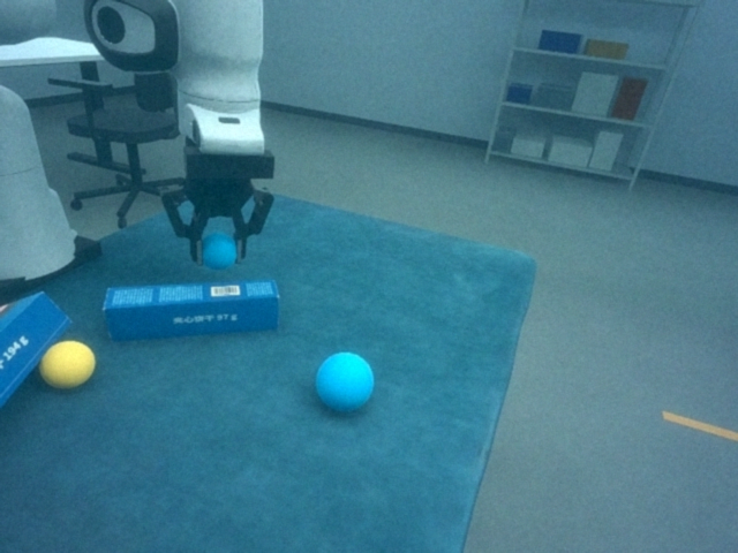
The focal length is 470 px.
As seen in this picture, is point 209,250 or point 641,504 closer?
point 209,250

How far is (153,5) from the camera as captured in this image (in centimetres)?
44.8

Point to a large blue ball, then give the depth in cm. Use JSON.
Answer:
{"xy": [336, 378], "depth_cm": 48.4}

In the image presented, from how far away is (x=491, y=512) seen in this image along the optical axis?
4.023ft

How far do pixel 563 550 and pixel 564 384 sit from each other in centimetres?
65.3

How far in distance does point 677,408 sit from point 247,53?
5.951ft

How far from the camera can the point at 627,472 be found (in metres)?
1.381

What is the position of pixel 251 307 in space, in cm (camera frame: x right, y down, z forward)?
(-14.9, 3.9, 59.9)

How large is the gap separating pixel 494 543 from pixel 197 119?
116.3 cm

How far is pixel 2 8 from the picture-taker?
534 mm

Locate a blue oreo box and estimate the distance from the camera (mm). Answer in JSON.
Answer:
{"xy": [255, 301], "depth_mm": 596}

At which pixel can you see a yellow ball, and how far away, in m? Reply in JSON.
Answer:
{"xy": [54, 366], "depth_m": 0.478}

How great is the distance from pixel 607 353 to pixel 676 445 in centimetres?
45.7

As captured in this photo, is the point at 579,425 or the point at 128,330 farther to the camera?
the point at 579,425

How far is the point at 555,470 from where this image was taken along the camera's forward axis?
136.2 cm

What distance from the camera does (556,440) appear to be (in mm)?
1462

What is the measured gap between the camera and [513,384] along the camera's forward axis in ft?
5.481

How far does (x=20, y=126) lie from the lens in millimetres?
583

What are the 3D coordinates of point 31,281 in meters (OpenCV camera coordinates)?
(-0.462, 0.007, 0.644)

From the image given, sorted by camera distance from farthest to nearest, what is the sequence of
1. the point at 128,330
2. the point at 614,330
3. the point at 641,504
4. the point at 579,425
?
the point at 614,330
the point at 579,425
the point at 641,504
the point at 128,330

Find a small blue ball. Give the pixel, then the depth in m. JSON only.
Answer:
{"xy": [213, 256], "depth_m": 0.605}
